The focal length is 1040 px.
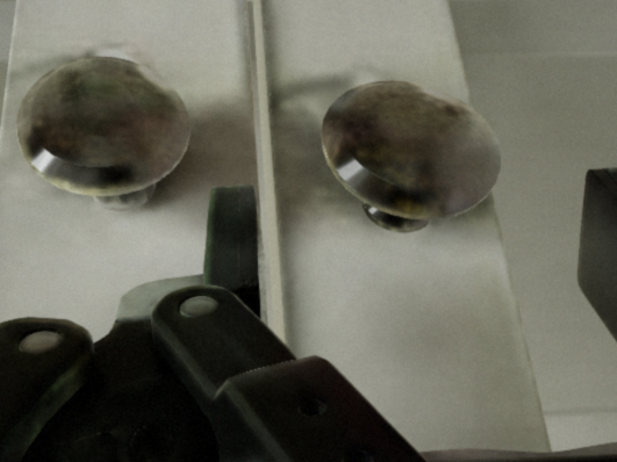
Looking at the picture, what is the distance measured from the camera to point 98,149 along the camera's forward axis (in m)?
0.18

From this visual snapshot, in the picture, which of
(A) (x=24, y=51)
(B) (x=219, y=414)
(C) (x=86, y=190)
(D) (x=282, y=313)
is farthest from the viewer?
(A) (x=24, y=51)

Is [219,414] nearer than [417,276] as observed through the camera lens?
Yes

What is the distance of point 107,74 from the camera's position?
7.64 inches

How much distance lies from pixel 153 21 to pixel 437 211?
87 millimetres

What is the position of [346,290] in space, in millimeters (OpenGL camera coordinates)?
(8, -12, -207)

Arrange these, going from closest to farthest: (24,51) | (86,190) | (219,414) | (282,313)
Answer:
1. (219,414)
2. (86,190)
3. (282,313)
4. (24,51)

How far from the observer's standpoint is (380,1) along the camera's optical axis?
0.26 meters

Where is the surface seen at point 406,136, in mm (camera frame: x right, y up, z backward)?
(19, 18, -199)

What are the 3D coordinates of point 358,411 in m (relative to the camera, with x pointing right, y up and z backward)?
(0.005, -0.017, -0.096)

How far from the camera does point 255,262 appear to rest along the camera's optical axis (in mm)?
138

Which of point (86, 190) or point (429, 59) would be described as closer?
point (86, 190)

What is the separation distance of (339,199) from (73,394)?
114 mm

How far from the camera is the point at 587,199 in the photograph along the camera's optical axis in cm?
16.8

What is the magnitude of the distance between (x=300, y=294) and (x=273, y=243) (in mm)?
24

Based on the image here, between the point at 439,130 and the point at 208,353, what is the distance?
0.10 meters

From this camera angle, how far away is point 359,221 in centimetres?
21.8

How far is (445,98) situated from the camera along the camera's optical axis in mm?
209

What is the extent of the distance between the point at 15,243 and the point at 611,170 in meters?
0.11

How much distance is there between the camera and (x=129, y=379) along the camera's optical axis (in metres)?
0.12

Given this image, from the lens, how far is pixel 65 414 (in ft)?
0.38

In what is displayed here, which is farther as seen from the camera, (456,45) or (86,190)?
(456,45)
